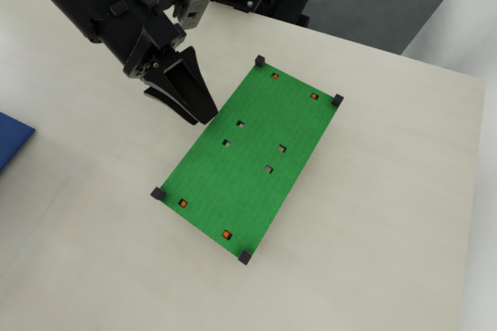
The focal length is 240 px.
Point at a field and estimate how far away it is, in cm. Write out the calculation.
Pixel: (218, 171)
Opposite edges: (198, 229), (288, 74)
Size in the image = √((288 - 198)² + (229 - 74)²) = 179 px
True size ≈ 20.5 cm
Distance = focal length × true size / size in the image = 240 × 20.5 / 179 = 27.5 cm
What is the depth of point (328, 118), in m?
0.283
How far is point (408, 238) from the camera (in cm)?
29.4
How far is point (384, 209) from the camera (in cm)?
30.7
